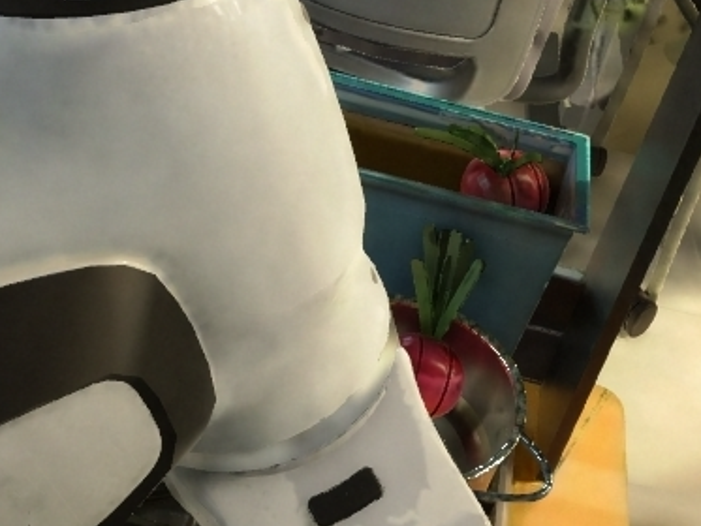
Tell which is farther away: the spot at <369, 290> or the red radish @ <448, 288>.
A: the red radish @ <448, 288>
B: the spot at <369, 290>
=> A
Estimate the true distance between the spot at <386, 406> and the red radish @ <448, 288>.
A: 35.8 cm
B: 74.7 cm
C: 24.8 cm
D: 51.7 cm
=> C
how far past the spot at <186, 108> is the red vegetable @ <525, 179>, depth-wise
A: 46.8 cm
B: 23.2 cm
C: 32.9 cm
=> C
